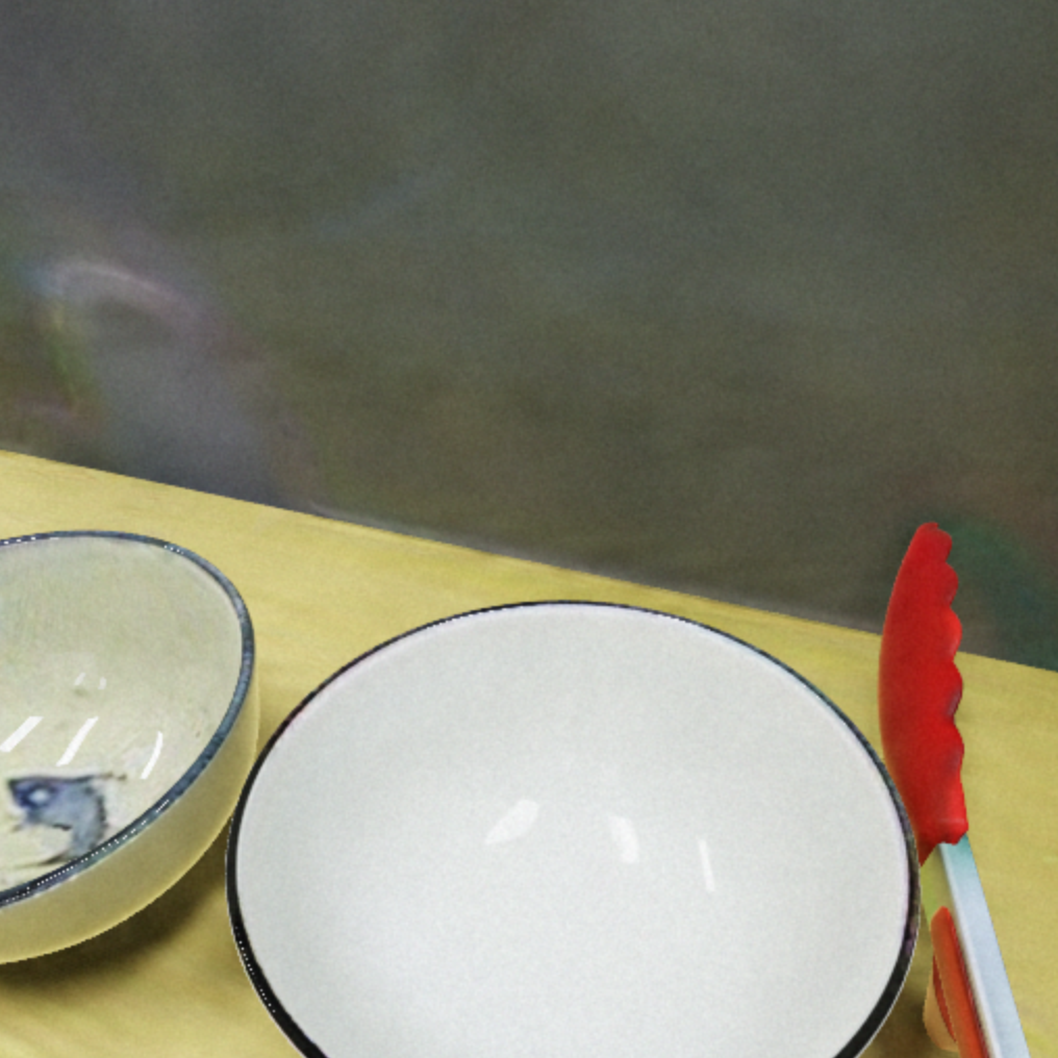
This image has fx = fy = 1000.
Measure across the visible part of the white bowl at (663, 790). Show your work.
Real size ≈ 12.7 cm
Edges: (271, 736), (872, 1036)
Size in pixels = √((872 - 271)² + (1036 - 736)²) = 672 px
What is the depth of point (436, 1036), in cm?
20.7
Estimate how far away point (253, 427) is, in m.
0.353
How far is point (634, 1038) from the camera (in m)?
0.211
